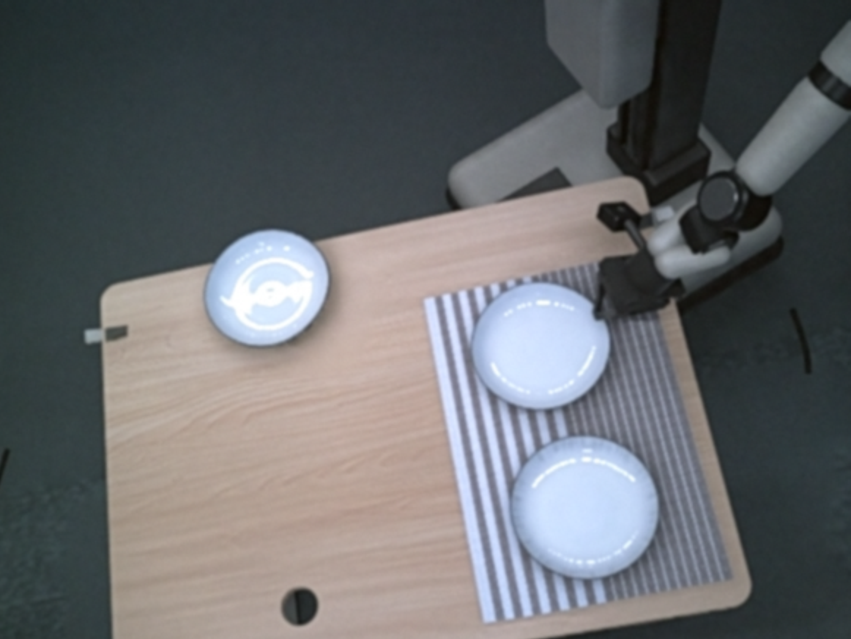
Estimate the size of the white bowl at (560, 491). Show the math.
Real size ≈ 18.0 cm
Edges: (510, 507), (659, 507)
Apparent size = 659 - 510 = 149 px
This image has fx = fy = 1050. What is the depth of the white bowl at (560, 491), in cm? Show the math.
Distance from the camera = focal length · real size / apparent size = 1050 · 18.0 / 149 = 126.8 cm
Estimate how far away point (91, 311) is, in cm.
233.3
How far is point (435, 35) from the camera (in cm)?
243.7
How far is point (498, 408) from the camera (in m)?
1.38
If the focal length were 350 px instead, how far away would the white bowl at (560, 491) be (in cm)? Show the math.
Distance from the camera = focal length · real size / apparent size = 350 · 18.0 / 149 = 42.3 cm
